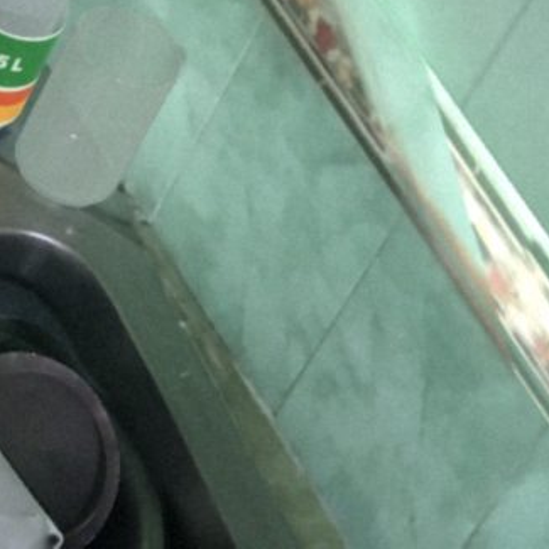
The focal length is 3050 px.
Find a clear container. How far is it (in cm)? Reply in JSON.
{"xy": [134, 70], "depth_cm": 237.6}
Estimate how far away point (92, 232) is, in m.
2.369
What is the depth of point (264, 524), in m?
2.229
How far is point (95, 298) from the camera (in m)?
2.335
